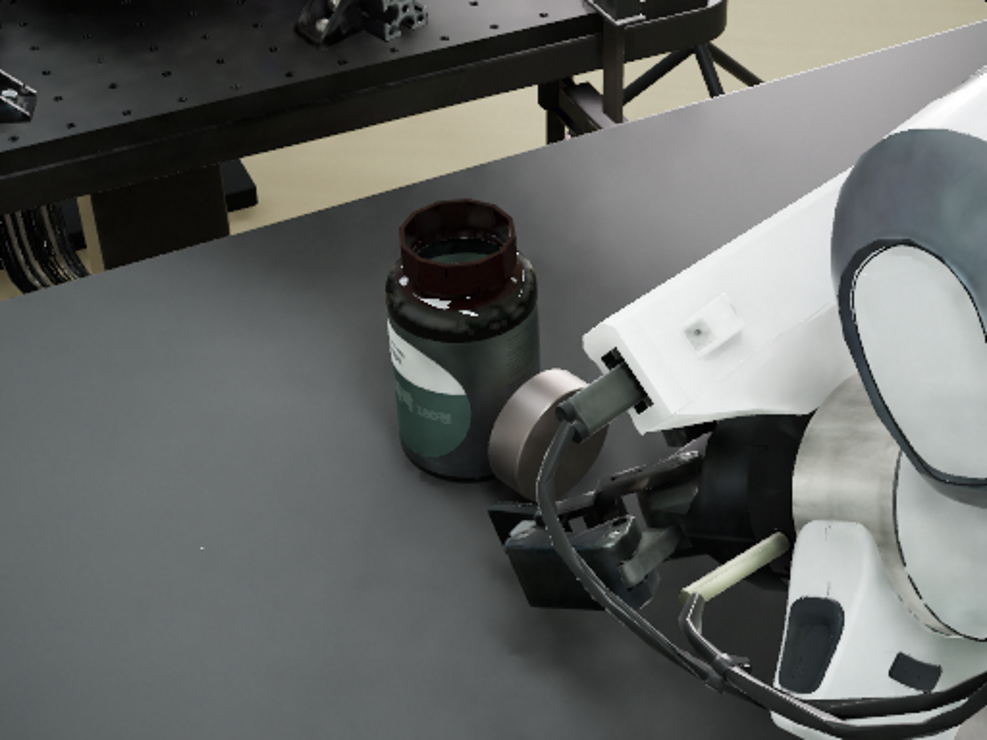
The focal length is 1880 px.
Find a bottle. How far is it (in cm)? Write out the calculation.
Position in the image: (477, 315)
Edges: (456, 200), (472, 483)
Size in the image = sqrt((472 - 456)**2 + (483 - 200)**2) = 283 px
Physical size ~ 12.2 cm
Distance = focal length * physical size / size in the image = 1880 * 12.2 / 283 = 81.0 cm
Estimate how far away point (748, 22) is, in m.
2.60
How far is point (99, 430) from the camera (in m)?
0.86
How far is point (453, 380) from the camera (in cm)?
77.6
